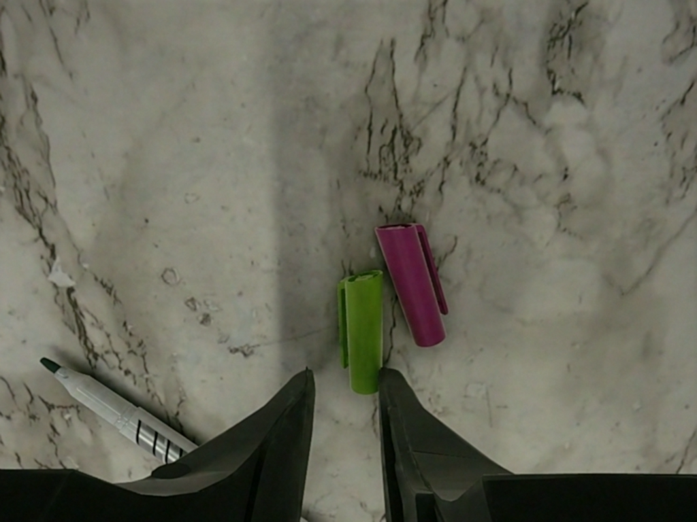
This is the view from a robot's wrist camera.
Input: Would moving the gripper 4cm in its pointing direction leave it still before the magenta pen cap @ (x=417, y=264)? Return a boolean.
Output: false
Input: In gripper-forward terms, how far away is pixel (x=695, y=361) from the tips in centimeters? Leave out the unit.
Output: 1.0
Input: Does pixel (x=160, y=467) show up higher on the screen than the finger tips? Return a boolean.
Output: false
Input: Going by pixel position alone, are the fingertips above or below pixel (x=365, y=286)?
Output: below
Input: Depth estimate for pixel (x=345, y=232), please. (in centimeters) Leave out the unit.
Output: 14.0
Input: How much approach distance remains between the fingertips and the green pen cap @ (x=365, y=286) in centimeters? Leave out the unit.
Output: 1.3
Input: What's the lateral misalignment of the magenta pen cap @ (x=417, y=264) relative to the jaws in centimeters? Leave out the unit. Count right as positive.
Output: 2.2
